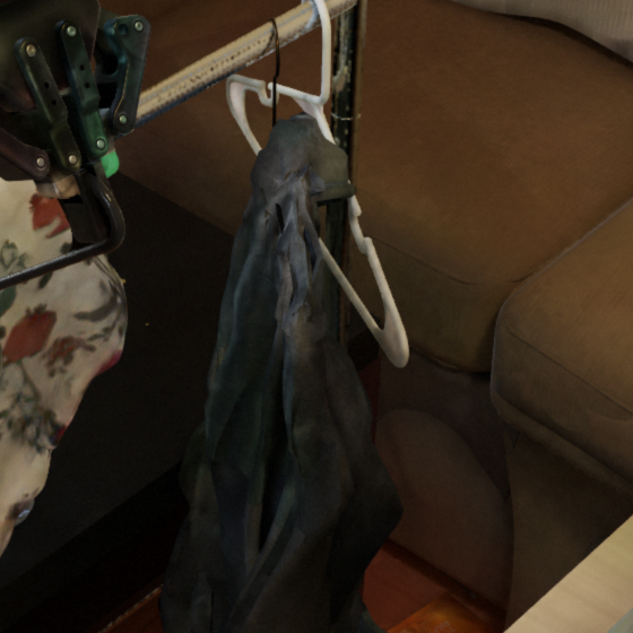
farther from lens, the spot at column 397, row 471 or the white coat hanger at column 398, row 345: The spot at column 397, row 471.
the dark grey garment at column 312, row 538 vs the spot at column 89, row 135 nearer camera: The spot at column 89, row 135.
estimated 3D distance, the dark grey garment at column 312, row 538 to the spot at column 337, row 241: 0.38 metres.
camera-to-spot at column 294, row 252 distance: 1.59 metres.
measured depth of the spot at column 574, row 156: 2.27 metres.
